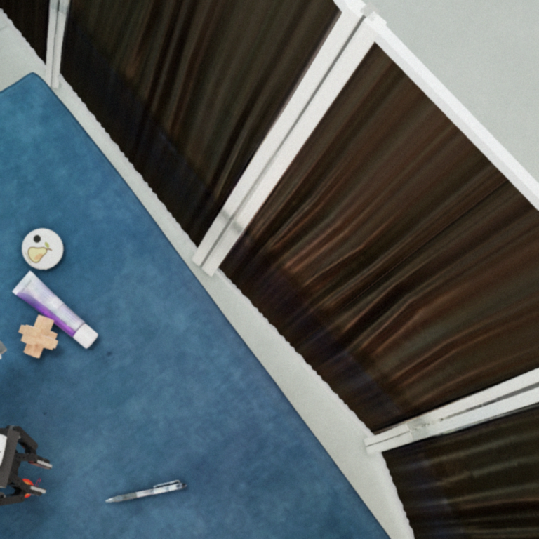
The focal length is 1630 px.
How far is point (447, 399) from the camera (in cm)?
293.2
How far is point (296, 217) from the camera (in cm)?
283.2
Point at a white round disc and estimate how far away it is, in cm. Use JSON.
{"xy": [47, 244], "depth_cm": 286.3}
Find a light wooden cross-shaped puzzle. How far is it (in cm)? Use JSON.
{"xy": [42, 336], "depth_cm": 279.5}
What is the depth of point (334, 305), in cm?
306.9
